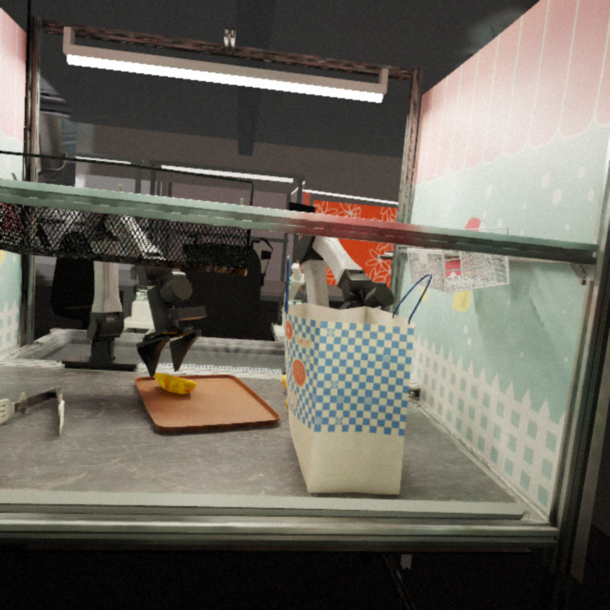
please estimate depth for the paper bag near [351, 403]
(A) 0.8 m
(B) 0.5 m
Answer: A
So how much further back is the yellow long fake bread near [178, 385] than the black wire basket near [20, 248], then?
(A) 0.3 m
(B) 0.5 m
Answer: B
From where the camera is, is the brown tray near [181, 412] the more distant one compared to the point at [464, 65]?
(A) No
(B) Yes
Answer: A
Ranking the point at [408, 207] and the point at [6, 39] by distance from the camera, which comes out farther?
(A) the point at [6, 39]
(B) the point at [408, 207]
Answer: B
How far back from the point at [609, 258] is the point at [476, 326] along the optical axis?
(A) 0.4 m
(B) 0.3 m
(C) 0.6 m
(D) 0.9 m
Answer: A
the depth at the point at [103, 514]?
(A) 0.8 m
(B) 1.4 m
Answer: A
